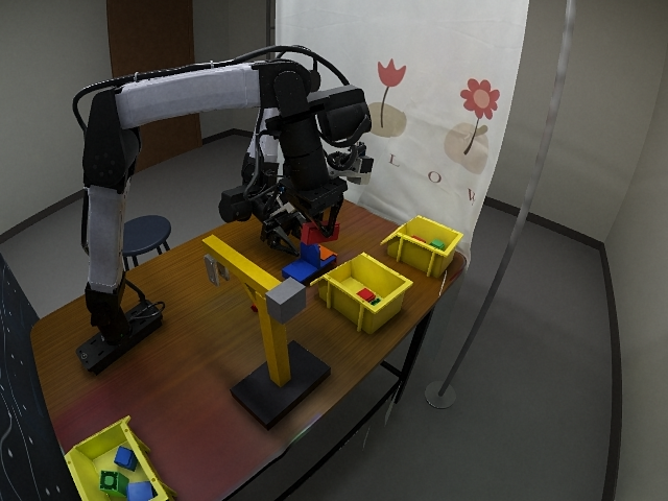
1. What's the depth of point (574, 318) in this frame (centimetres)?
The range from the camera to point (574, 318) is 163.3 centimeters.
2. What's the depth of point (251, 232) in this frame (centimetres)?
The range from the camera to point (251, 232) is 90.4 centimeters.
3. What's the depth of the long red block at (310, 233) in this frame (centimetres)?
The range from the camera to the long red block at (310, 233) is 52.6 centimeters.
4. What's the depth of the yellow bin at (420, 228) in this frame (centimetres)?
The range from the camera to the yellow bin at (420, 228) is 86.1 centimeters.
